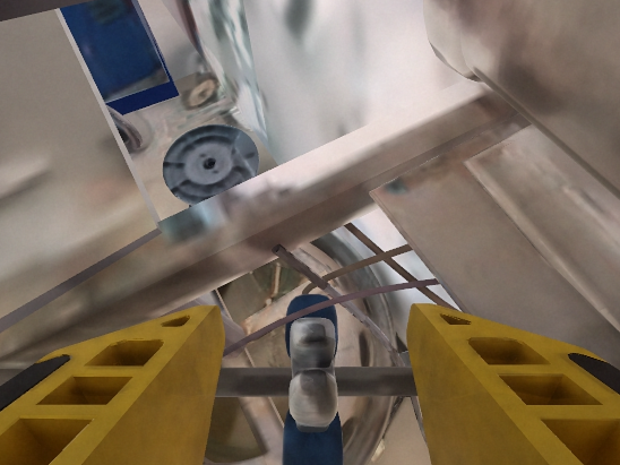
Q: Is the spot at pixel column 134, row 226 or the spot at pixel column 180, row 356 the nearer one?
A: the spot at pixel column 180, row 356
Q: As seen in the photo, which lies farther from the camera: the spot at pixel column 98, row 224 or the spot at pixel column 75, row 2?
A: the spot at pixel column 98, row 224
Q: Please report the distance between the lens and the spot at pixel column 472, row 237.
A: 12.5 cm
Q: Which is closer to where the photo was taken from, the spot at pixel column 341, row 238 or the spot at pixel column 458, row 367?
A: the spot at pixel column 458, row 367
